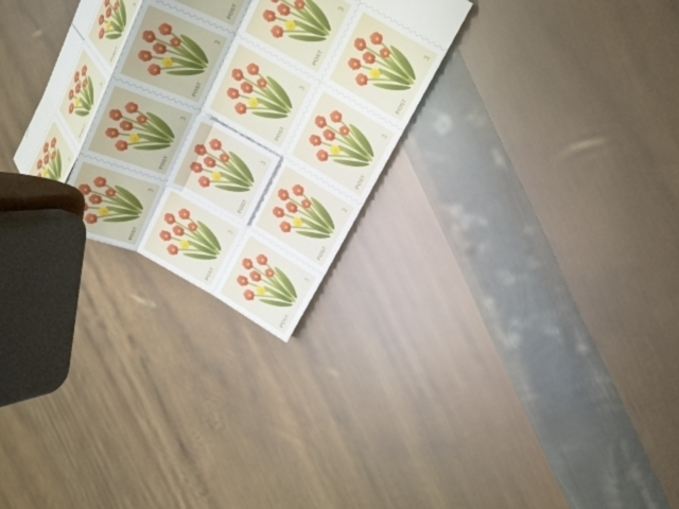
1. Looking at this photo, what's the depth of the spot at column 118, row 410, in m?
Estimated at 0.275 metres.
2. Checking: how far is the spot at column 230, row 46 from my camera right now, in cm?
I'd estimate 23.2 centimetres.
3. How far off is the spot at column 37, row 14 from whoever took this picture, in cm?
Roughly 25.8 centimetres.
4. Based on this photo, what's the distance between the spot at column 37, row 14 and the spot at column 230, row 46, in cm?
I'd say 6.6 centimetres.
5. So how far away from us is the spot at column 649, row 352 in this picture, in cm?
That's 21.9 centimetres.
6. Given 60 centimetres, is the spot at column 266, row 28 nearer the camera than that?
yes
